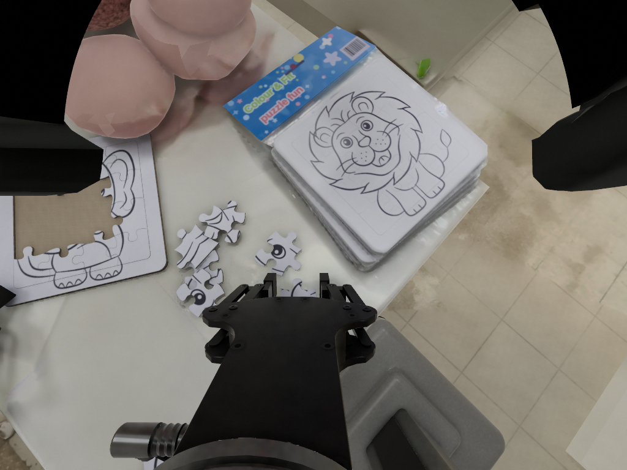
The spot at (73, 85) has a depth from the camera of 7.8 inches.
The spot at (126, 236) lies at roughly 8.6 inches from the camera.
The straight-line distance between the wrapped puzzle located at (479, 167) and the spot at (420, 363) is 31.5 inches.
